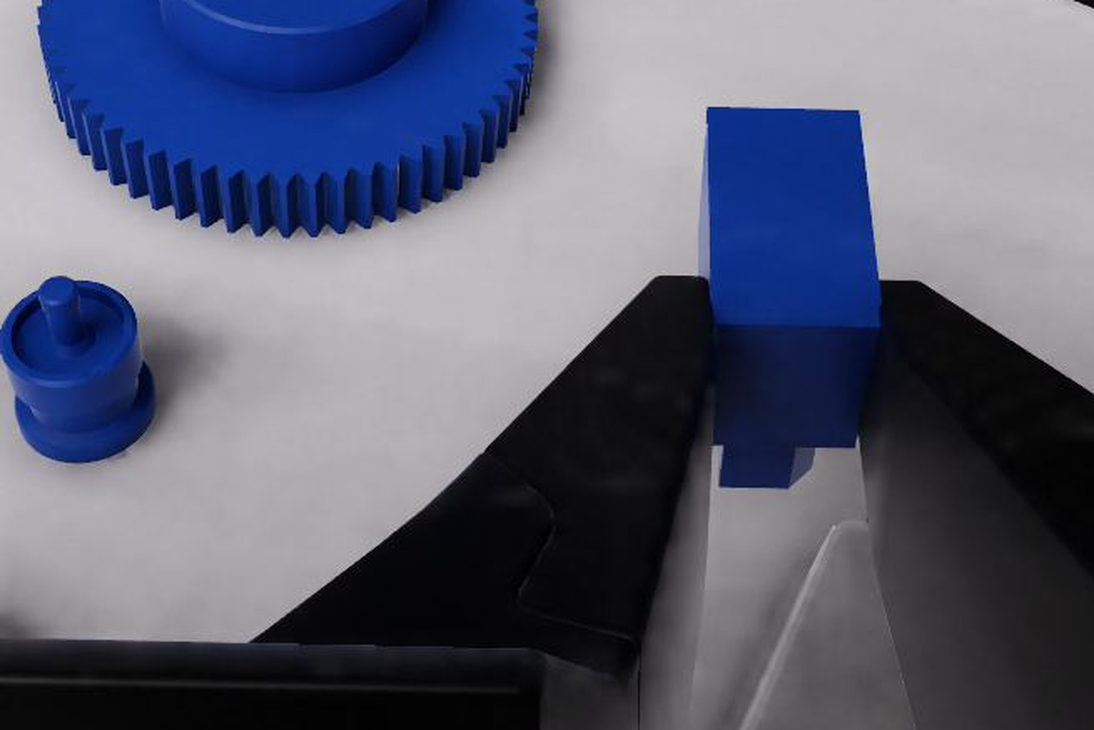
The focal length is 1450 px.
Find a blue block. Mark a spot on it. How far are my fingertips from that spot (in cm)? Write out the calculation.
Where the fingertips would meet: at (766, 343), depth ≈ 11.0 cm
Blue block: at (804, 192), depth ≈ 10.8 cm
Forward = object depth - fingertip depth = 10.8 - 11.0 = -0.2 cm
Right of the fingertips ≈ 0.3 cm
Down from the fingertips ≈ -1.2 cm
Straight-line distance = √(forward² + right² + down²) = √((-0.2)² + 0.3² + (-1.2)²) = 1.3 cm
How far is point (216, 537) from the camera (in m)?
0.149
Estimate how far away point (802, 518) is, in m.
0.160
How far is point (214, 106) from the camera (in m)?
0.174
